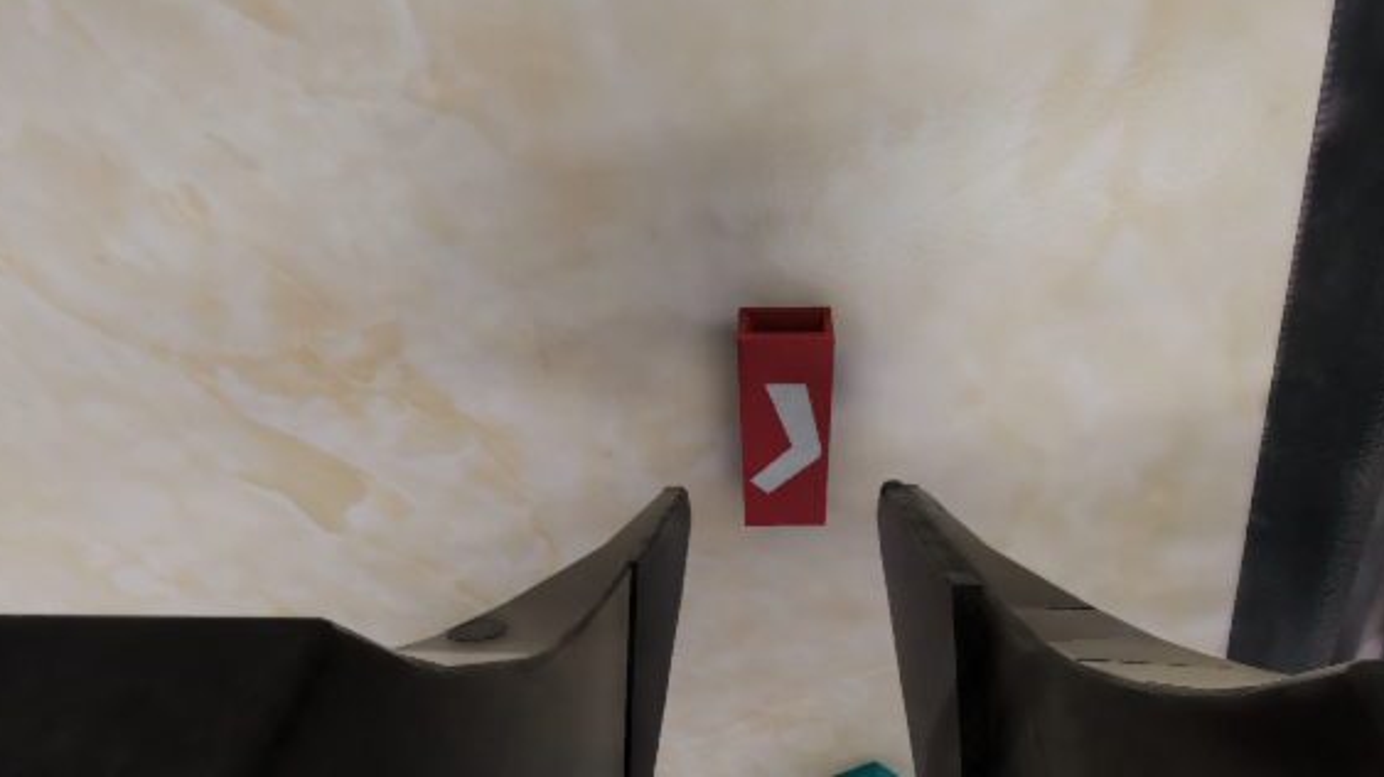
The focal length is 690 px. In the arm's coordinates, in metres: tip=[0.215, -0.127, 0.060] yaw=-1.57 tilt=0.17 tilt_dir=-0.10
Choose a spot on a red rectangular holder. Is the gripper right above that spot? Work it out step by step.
Red rectangular holder: pixel (780, 470)
Spot straight below the gripper: (789, 424)
Gap right in the picture ≈ -0.002 m
Gap up in the picture ≈ -0.015 m
Picture right, in the arm's axes = (cos(yaw), sin(yaw)) = (cos(-1.57), sin(-1.57)) = (0.001, -1.000)
Picture up, in the arm's axes = (-sin(yaw), cos(yaw)) = (1.000, 0.001)
Move = gap right · picture right + gap up · picture up = -0.002 · (0.001, -1.000) + (-0.015) · (1.000, 0.001) = (-0.015, 0.002) m
Target = tip + move = (0.215, -0.127) + (-0.015, 0.002) = (0.200, -0.125) m
Length of the move = √((-0.015)² + 0.002²) = 0.015 m
Lined up (within 0.02 m)? 0.015 < 0.02, so yes
